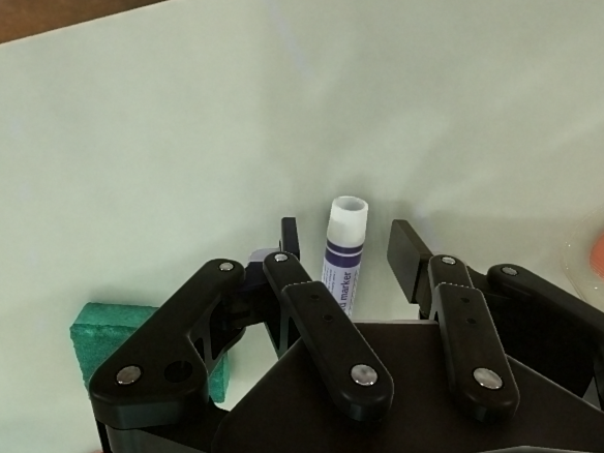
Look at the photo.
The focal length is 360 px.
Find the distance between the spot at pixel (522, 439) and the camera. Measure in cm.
The spot at pixel (522, 439) sits about 7.1 cm away.
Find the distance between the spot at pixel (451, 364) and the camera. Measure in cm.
The spot at pixel (451, 364) sits about 8.1 cm away.
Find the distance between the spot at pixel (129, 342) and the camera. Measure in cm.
The spot at pixel (129, 342) sits about 8.3 cm away.
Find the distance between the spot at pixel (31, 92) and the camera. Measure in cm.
The spot at pixel (31, 92) sits about 14.3 cm away.
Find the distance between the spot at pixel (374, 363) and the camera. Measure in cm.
The spot at pixel (374, 363) sits about 7.6 cm away.
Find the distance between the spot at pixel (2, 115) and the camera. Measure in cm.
The spot at pixel (2, 115) sits about 14.7 cm away.
